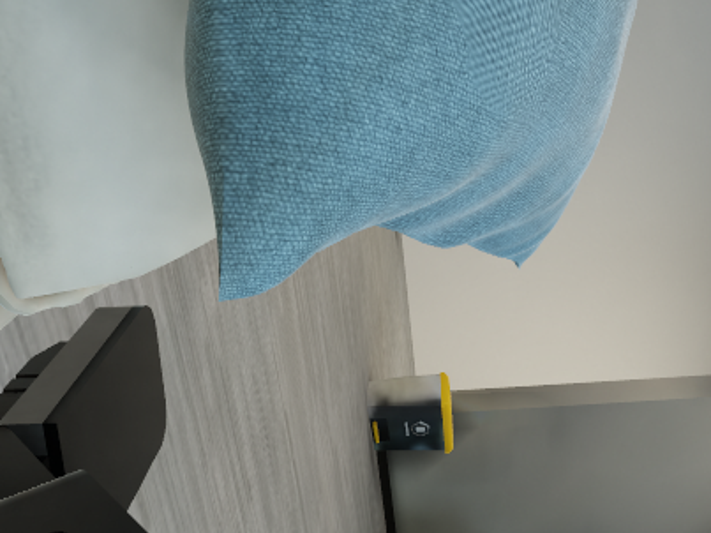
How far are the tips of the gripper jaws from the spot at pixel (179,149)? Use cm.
Estimated at 27.8 cm.

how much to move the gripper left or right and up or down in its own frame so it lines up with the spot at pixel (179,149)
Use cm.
Move 10.8 cm to the left and 3.1 cm down.

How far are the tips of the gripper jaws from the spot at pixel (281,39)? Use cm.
Estimated at 13.3 cm.

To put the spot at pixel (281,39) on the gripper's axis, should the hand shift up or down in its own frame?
It's up.

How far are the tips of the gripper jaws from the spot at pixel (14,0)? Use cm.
Estimated at 26.7 cm.

